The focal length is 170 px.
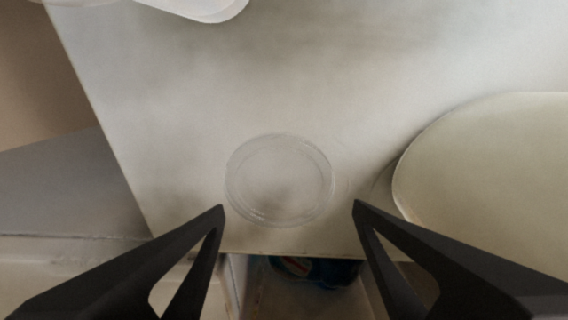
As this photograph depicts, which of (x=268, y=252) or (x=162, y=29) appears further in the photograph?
(x=268, y=252)

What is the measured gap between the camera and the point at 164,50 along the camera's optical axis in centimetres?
13.8

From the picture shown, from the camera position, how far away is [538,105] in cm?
11.1

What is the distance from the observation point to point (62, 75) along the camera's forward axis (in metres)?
0.909

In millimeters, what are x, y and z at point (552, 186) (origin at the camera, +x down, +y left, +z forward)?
(13, -130, 80)

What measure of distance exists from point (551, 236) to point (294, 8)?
0.630 ft

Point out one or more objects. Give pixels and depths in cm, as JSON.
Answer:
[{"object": "clear plastic lid", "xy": [272, 173], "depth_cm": 17.5}]

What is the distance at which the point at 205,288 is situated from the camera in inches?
3.44

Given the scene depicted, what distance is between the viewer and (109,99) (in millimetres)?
156

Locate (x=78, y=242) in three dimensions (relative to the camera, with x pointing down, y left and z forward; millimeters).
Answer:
(152, 379, 305)

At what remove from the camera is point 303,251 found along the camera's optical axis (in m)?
0.257

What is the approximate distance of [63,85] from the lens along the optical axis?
93.4 cm

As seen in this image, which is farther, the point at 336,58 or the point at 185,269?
the point at 185,269

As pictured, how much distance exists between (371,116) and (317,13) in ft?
0.318

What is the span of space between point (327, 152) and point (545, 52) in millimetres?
189

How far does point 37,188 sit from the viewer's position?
1.480 feet

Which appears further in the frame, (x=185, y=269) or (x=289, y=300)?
(x=289, y=300)

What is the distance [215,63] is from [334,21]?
0.101m
